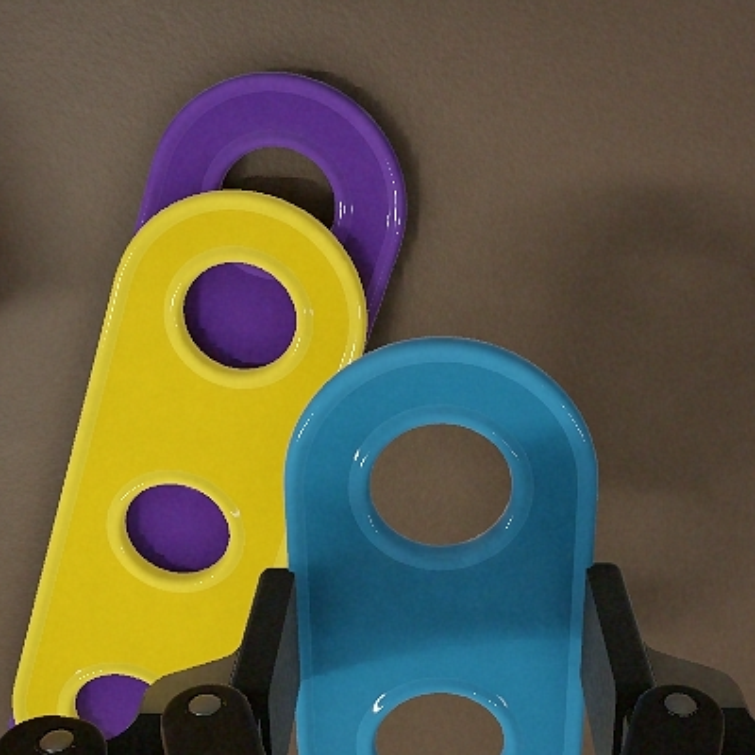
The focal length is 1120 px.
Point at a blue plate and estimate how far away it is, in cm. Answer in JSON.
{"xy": [459, 637], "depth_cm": 19.4}
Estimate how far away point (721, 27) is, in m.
0.213
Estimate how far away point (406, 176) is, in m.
0.225
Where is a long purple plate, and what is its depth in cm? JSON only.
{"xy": [374, 165], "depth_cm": 21.9}
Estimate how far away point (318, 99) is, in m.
0.215
